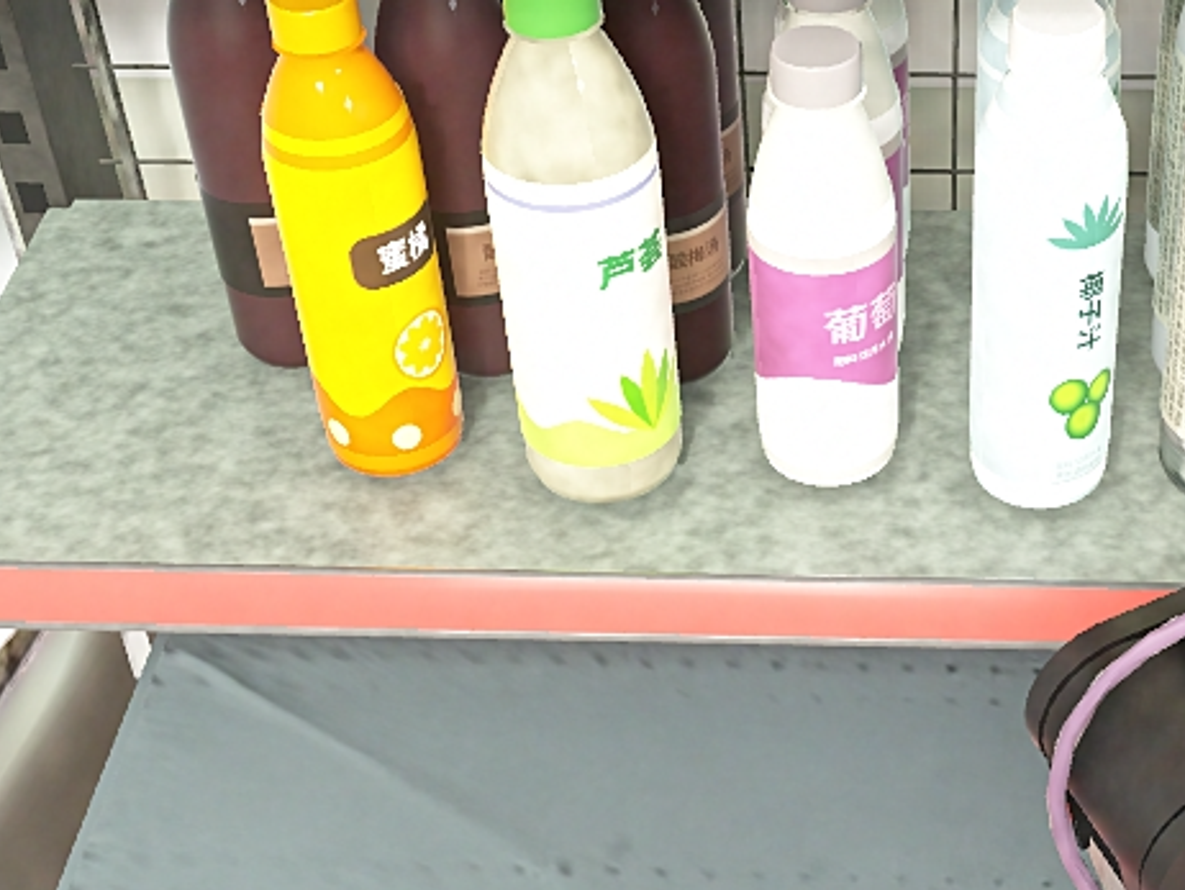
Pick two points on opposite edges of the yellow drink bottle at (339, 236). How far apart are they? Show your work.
Physical span ≈ 6.1 cm
Endpoints: (282, 247), (430, 220)
Apparent span = √((430 - 282)² + (247 - 220)²) = 150 px
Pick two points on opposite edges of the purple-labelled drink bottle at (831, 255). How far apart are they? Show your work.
Physical span ≈ 6.0 cm
Endpoints: (748, 255), (897, 255)
Apparent span = 897 - 748 = 149 px
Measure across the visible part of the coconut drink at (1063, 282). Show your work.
Physical span ≈ 6.0 cm
Endpoints: (972, 278), (1120, 285)
Apparent span = √((1120 - 972)² + (285 - 278)²) = 148 px
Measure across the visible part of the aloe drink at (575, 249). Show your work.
Physical span ≈ 6.9 cm
Endpoints: (495, 258), (666, 239)
Apparent span = √((666 - 495)² + (258 - 239)²) = 172 px
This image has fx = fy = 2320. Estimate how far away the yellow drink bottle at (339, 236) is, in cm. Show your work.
Distance from the camera = focal length · physical span / apparent span = 2320 · 6.1 / 150 = 94.3 cm
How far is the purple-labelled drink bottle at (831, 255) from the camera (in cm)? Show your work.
Distance from the camera = focal length · physical span / apparent span = 2320 · 6.0 / 149 = 93.4 cm
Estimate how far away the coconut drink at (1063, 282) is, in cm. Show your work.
Distance from the camera = focal length · physical span / apparent span = 2320 · 6.0 / 148 = 94.1 cm
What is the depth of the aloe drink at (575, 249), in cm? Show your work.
Distance from the camera = focal length · physical span / apparent span = 2320 · 6.9 / 172 = 93.1 cm
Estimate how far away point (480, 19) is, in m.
0.959
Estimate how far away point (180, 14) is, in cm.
96.2
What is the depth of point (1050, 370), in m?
0.942
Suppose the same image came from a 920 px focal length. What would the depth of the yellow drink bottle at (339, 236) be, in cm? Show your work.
Distance from the camera = focal length · physical span / apparent span = 920 · 6.1 / 150 = 37.4 cm
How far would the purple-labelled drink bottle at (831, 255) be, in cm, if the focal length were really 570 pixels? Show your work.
Distance from the camera = focal length · physical span / apparent span = 570 · 6.0 / 149 = 23.0 cm
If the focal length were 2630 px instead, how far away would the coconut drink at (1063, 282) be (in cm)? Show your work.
Distance from the camera = focal length · physical span / apparent span = 2630 · 6.0 / 148 = 106.6 cm
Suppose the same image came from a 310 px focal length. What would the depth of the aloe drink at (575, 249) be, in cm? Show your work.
Distance from the camera = focal length · physical span / apparent span = 310 · 6.9 / 172 = 12.4 cm
